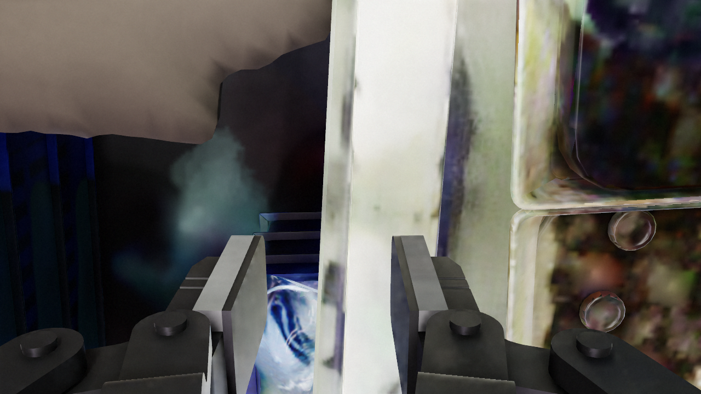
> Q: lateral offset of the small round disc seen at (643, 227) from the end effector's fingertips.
Right: 9.4 cm
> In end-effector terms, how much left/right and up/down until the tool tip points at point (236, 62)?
Left: 7.0 cm / up: 1.1 cm
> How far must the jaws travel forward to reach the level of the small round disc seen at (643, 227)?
5.4 cm
